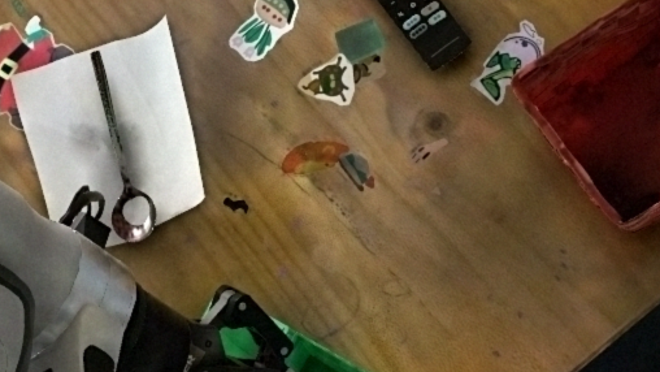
**Question:** Give the depth of the red woven basket at (639, 155) relative to the camera.
**Answer:** 1.33 meters.

**Question:** Please tell me the depth of the metal spoon at (135, 236) as seen from the camera.
**Answer:** 1.37 meters.

**Question:** Estimate depth: the white paper sheet at (148, 134).
**Answer:** 1.40 meters.

**Question:** Work out how far point (101, 272) is from the camera's viewpoint.
**Answer:** 1.08 meters.

**Question:** Along the viewing direction, how far away is point (632, 9)?
**Answer:** 1.28 meters.

**Question:** Find the depth of point (577, 135).
**Answer:** 1.34 meters.

